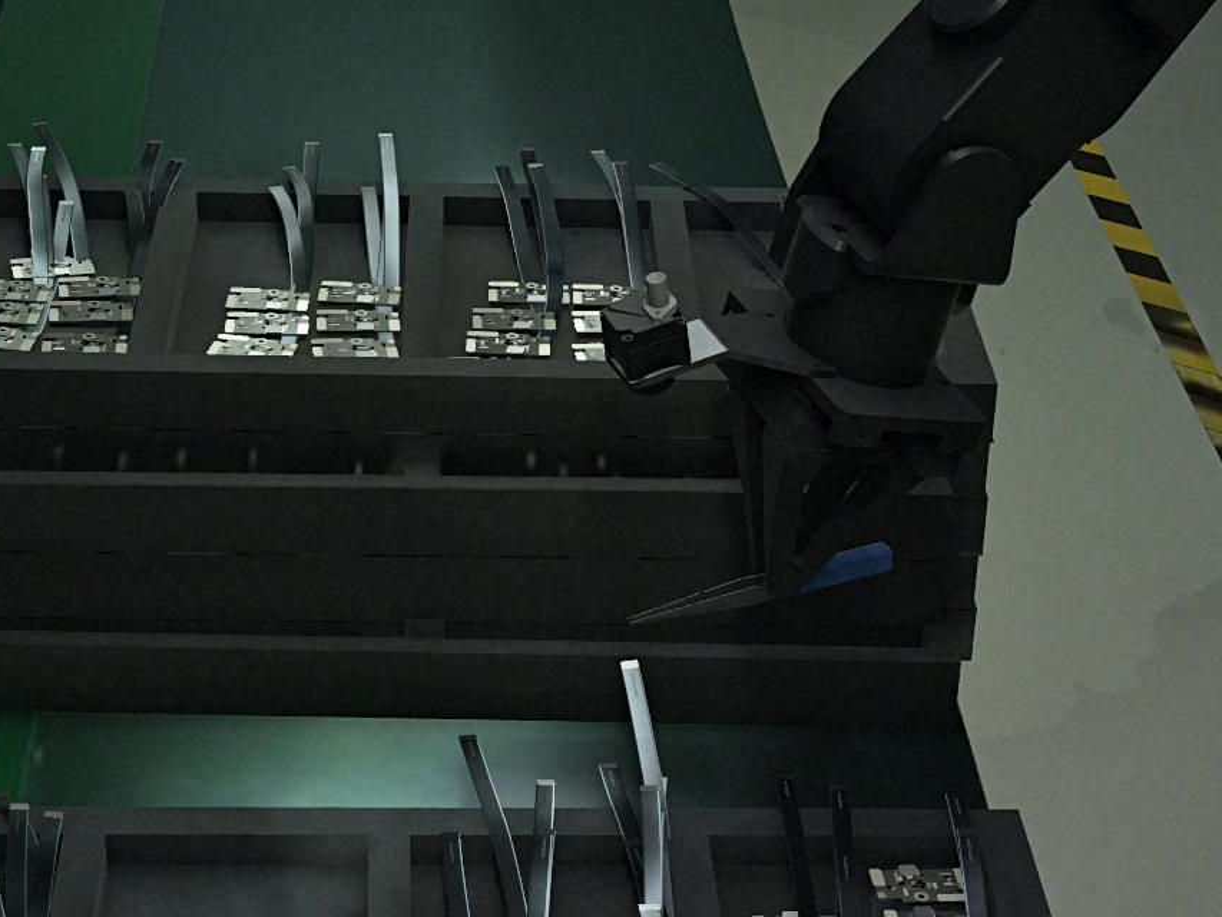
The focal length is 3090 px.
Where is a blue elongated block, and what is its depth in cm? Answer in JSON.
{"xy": [841, 568], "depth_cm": 120.8}
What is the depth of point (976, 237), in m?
1.107
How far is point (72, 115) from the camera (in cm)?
192.9
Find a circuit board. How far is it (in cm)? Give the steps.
Location: (100, 307)
Edge pixels: (50, 313), (132, 310)
Span in the image = sqrt((132 - 50)^2 + (313 - 310)^2) = 82 px
Real span ≈ 3.6 cm
Depth = focal length * real span / span in the image = 3090 * 3.6 / 82 = 135.7 cm
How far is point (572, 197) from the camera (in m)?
1.474
